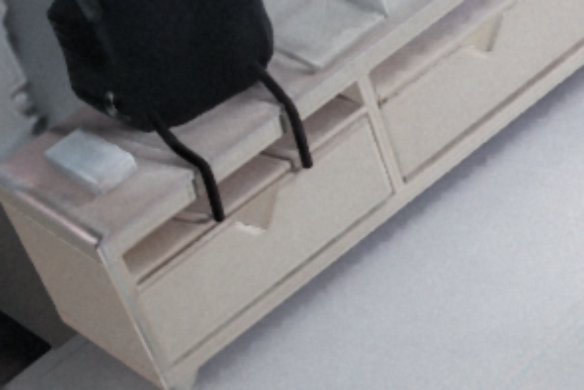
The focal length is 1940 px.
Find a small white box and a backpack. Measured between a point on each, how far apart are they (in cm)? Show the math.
Small white box: at (94, 155), depth ≈ 352.2 cm
Backpack: at (179, 42), depth ≈ 345.6 cm
Difference in the image plane ≈ 25.7 cm
Depth difference = 352.2 − 345.6 = 6.6 cm
Total distance = √(difference in the image plane² + depth difference²) = √(25.7² + 6.6²) = 26.5 cm
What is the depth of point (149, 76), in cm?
349.2
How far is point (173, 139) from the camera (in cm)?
349.7
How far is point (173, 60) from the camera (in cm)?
347.8
